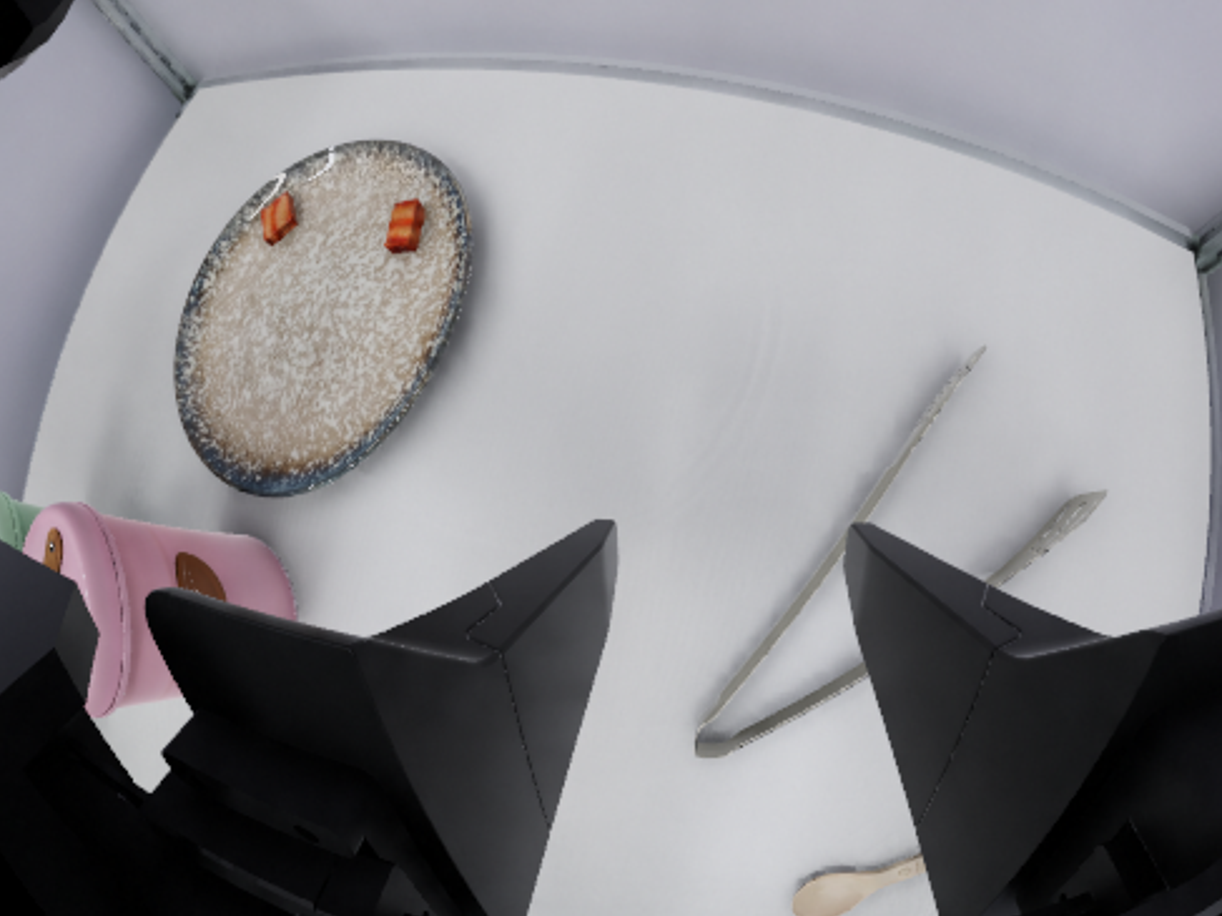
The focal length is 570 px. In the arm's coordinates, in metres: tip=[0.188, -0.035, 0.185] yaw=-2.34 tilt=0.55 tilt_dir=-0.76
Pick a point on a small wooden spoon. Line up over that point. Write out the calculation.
Small wooden spoon: pixel (834, 889)
Going straight down, the gripper lands at: (714, 554)
Offset right in the picture ≈ 0.076 m
Offset up in the picture ≈ -0.211 m
Picture right, in the arm's axes = (cos(yaw), sin(yaw)) = (cos(-2.34), sin(-2.34)) = (-0.696, -0.718)
Picture up, in the arm's axes = (-sin(yaw), cos(yaw)) = (0.718, -0.696)
Move = offset right × picture right + offset up × picture up = 0.076 × (-0.696, -0.718) + (-0.211) × (0.718, -0.696) = (-0.204, 0.092) m
Goal = tip + move = (0.188, -0.035) + (-0.204, 0.092) = (-0.016, 0.057) m
Length of the move = √((-0.204)² + 0.092²) = 0.224 m
Lined up to begin with (within 0.02 m)? 0.224 ≥ 0.02, so no
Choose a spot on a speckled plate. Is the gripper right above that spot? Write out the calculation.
Speckled plate: pixel (267, 355)
Going straight down, the gripper lands at: (714, 554)
Offset right in the picture ≈ -0.318 m
Offset up in the picture ≈ 0.111 m
Picture right, in the arm's axes = (cos(yaw), sin(yaw)) = (cos(-2.34), sin(-2.34)) = (-0.696, -0.718)
Picture up, in the arm's axes = (-sin(yaw), cos(yaw)) = (0.718, -0.696)
Move = offset right × picture right + offset up × picture up = -0.318 × (-0.696, -0.718) + 0.111 × (0.718, -0.696) = (0.301, 0.151) m
Goal = tip + move = (0.188, -0.035) + (0.301, 0.151) = (0.489, 0.116) m
Length of the move = √(0.301² + 0.151²) = 0.337 m
Lined up (within 0.02 m)? 0.337 ≥ 0.02, so no
